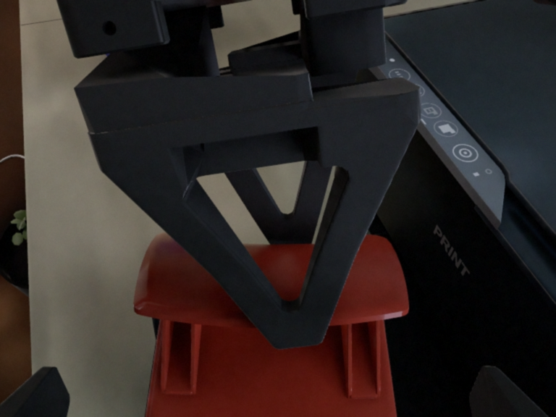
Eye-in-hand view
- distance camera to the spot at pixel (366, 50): 116 mm
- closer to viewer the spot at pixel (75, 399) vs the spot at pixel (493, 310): the spot at pixel (493, 310)
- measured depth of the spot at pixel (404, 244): 338 mm
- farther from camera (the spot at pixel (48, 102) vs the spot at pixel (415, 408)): the spot at pixel (48, 102)
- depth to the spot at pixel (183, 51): 118 mm
